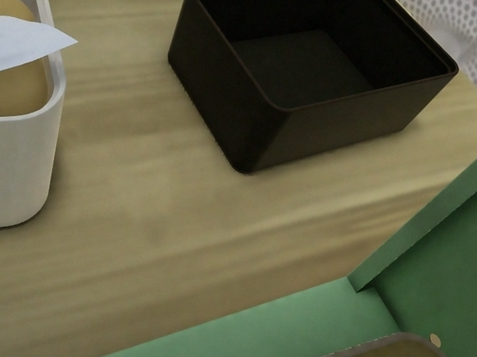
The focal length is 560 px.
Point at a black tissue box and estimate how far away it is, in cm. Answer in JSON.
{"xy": [246, 78], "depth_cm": 31.8}
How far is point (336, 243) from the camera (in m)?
0.336
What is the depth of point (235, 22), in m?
0.414
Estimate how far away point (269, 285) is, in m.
0.307
